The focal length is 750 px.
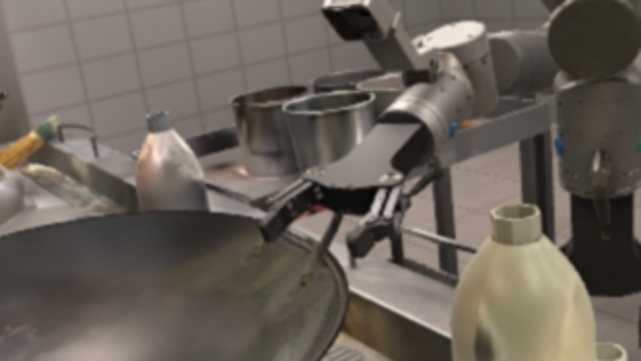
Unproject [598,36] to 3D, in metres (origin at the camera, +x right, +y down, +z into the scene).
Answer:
(0.170, -0.088, 0.473)

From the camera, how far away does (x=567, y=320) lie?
1.523ft

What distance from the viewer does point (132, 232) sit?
0.784m

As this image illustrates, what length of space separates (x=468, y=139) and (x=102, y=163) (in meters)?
0.782

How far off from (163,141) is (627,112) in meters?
0.562

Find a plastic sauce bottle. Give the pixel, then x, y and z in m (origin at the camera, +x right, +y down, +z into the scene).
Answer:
(157, 166), at (-0.199, -0.017, 0.898)

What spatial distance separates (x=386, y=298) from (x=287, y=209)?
0.297 metres

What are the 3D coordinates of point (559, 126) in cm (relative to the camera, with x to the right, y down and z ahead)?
(16.5, -3.7, 53.2)

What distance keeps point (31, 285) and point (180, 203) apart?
0.220 metres

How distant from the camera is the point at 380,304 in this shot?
32.27 inches

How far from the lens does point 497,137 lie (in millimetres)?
1563

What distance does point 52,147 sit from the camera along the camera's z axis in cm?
188.7

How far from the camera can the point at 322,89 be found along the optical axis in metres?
1.621

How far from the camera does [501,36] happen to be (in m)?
0.744

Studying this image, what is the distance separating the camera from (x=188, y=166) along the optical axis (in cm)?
91.3
